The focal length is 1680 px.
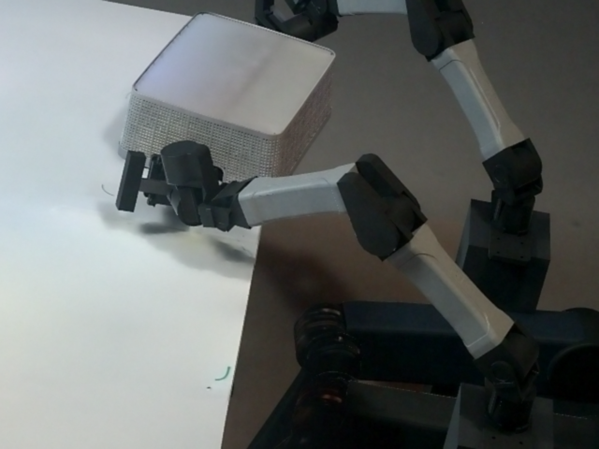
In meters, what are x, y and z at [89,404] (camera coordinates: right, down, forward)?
(-0.284, 0.243, 2.268)

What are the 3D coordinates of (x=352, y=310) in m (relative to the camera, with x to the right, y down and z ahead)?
(0.090, 0.146, 2.864)

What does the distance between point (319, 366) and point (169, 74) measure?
21.49 inches

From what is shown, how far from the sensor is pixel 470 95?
2.81m

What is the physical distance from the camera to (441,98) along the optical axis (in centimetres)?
456.4

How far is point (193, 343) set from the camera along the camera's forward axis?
7.881 ft

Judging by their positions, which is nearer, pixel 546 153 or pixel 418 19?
pixel 418 19

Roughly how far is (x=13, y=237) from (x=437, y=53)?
784 mm

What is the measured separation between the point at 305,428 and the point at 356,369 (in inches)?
7.61

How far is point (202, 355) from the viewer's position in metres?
2.38

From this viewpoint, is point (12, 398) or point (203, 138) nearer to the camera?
point (12, 398)

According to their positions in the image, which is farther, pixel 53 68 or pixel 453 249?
pixel 453 249

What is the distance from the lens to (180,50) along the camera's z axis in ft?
9.24

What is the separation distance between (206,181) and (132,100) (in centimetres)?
28.1

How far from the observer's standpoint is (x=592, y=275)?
4.00 metres

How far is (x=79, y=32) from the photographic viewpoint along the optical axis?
306.5 centimetres

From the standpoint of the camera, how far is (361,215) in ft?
7.70

